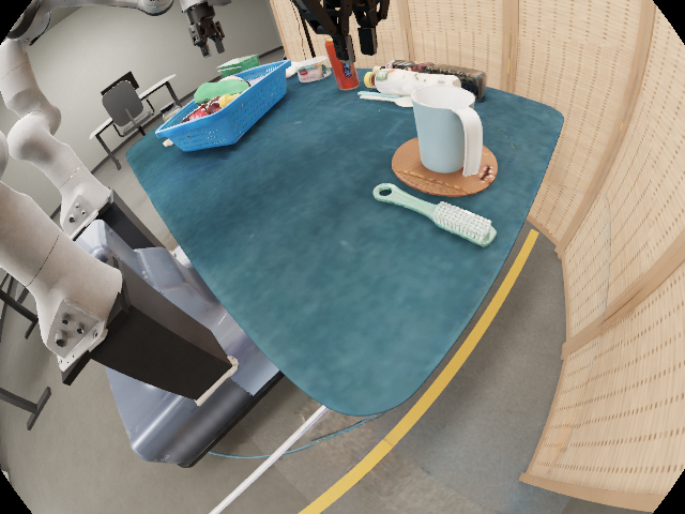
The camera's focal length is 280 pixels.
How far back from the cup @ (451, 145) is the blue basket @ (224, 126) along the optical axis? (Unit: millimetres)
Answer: 196
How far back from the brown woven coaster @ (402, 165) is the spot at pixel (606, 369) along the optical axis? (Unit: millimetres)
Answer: 57
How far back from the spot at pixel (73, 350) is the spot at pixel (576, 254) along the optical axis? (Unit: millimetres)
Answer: 515
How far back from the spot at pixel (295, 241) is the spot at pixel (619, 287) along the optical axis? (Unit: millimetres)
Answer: 151
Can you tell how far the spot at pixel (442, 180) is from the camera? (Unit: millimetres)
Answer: 341
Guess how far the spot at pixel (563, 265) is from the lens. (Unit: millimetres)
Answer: 906
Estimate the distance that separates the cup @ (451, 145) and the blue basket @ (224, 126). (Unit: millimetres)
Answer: 451
